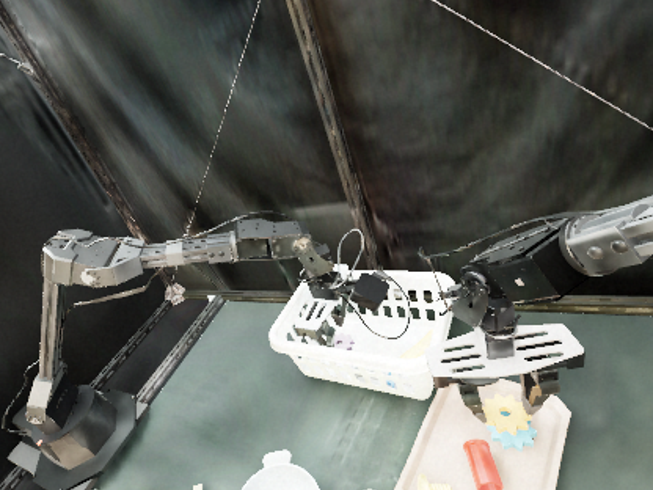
Q1. depth from camera for the red cylinder at (488, 479)
A1. 460mm

Q2. Which is farther from the spot the photo was taken from, the surface at (68, 173) or the surface at (308, 277)?
A2. the surface at (68, 173)

Q3. Which of the surface at (71, 120) or the surface at (375, 127) is the shorter distance from the camera?
A3. the surface at (375, 127)

Q4. What's the camera depth reading for the surface at (306, 52)?
A4. 558mm

Q5. If I'm looking through this camera, how far away is the surface at (8, 242)?
A5. 680mm

Q6. What is the distance between the camera and the surface at (30, 18)?
A6. 678mm

